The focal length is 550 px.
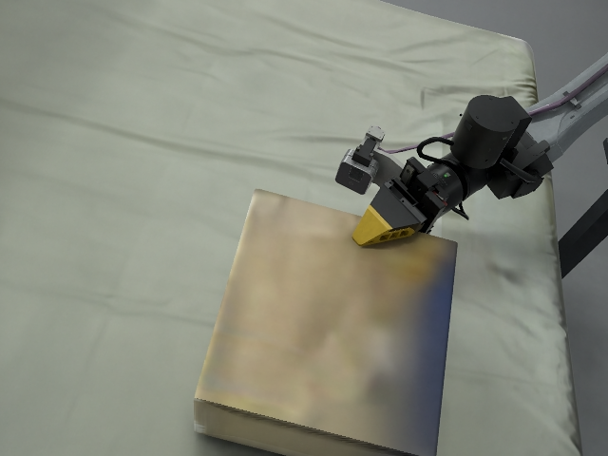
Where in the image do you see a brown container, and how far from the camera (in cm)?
(275,385), 49.6 cm

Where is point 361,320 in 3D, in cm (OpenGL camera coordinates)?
(5.6, -9.1, -54.1)

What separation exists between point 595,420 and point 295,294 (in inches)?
38.71

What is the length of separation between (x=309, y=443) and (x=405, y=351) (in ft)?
0.42

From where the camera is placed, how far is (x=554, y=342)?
2.473ft

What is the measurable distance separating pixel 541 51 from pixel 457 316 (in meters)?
1.68

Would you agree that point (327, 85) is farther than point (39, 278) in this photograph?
Yes

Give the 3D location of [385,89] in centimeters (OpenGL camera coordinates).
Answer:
(15.0, 25.6, -102.0)

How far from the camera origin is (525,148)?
65.3 centimetres

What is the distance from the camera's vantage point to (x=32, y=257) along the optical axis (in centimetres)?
69.1

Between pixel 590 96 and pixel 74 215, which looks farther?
pixel 74 215

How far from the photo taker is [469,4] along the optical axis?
2.20 m

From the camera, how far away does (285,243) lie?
57.2 cm

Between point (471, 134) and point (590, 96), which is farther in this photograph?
point (590, 96)

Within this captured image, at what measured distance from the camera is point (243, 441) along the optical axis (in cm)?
58.2

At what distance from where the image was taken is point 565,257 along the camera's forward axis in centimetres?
113.3

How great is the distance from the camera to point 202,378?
0.49m

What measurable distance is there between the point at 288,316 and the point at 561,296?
48.9cm
